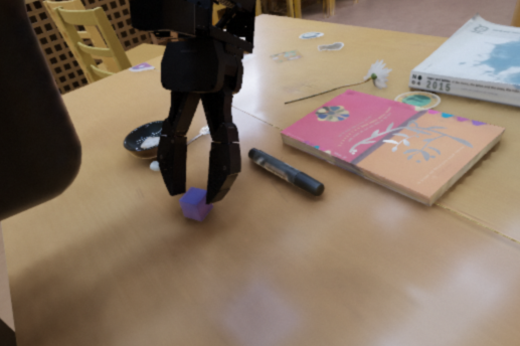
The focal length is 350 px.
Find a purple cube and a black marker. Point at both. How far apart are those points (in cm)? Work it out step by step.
Purple cube: pixel (190, 199), depth ≈ 43.5 cm
Black marker: pixel (288, 171), depth ≈ 45.3 cm
Offset across the image ≈ 13.0 cm
Depth offset = 45.3 − 43.5 = 1.8 cm
Total distance = √(offset across the image² + depth offset²) = √(13.0² + 1.8²) = 13.1 cm
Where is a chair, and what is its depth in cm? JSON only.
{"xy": [83, 54], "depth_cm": 154.9}
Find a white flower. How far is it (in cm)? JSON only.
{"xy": [380, 78], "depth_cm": 60.5}
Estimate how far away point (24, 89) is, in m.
0.219
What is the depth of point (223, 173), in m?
0.399
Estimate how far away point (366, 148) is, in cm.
45.8
